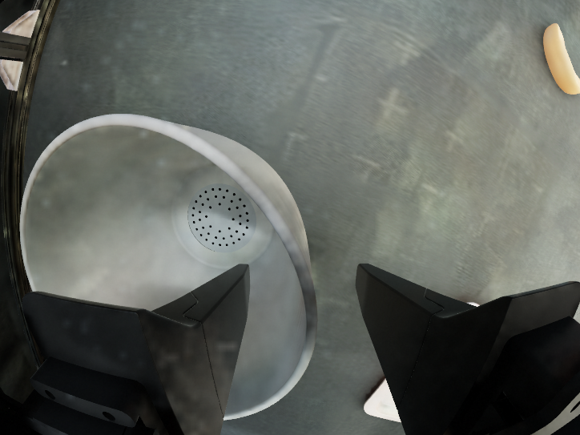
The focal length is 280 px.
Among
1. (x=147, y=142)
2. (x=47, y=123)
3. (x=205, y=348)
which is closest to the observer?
(x=205, y=348)

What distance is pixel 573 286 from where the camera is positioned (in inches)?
1.41

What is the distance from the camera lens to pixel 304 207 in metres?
0.182

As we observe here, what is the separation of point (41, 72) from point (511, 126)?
393mm

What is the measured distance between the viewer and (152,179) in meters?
0.158

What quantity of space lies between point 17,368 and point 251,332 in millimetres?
424

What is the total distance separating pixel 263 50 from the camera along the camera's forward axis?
0.155m

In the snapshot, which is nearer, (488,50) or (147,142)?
(147,142)

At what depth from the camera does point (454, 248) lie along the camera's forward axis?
18.2cm

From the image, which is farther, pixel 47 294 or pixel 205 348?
pixel 205 348

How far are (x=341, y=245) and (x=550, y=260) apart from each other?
0.660ft

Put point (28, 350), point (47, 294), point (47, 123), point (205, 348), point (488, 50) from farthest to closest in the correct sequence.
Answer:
1. point (28, 350)
2. point (47, 123)
3. point (488, 50)
4. point (205, 348)
5. point (47, 294)

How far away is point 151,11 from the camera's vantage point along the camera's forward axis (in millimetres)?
150

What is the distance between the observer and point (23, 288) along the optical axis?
223 millimetres

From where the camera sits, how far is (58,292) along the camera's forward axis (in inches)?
3.98

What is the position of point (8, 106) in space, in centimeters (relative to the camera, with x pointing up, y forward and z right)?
(10.2, 15.7, -26.4)

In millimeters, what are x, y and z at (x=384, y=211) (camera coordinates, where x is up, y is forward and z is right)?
(4, 179, 62)

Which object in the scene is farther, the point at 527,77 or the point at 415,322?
the point at 527,77

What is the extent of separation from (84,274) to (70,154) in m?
0.072

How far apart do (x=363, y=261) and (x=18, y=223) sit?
34.0 centimetres

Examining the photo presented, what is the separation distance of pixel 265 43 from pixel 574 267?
33.7cm

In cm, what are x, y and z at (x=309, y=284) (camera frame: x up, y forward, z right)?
(-1.8, 7.3, 0.5)

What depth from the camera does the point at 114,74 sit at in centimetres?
16.5
